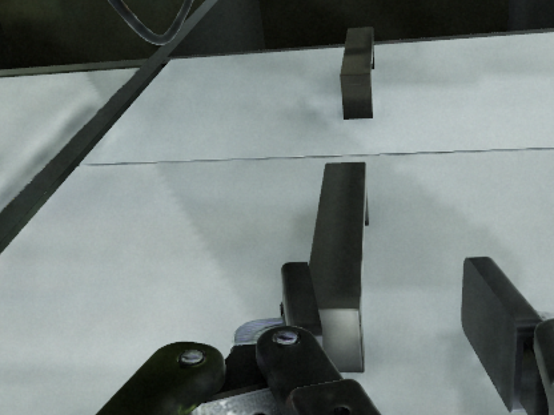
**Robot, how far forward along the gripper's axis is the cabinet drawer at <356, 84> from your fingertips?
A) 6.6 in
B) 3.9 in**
A)

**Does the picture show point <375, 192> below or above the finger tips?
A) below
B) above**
B)

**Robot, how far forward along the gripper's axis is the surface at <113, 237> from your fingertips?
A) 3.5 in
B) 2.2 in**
A)

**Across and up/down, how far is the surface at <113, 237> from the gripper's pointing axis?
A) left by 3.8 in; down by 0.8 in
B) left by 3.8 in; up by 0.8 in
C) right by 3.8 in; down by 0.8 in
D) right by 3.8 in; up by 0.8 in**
A)

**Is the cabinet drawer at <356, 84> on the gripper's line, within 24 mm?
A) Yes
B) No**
B)

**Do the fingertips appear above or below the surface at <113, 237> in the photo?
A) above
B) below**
B)

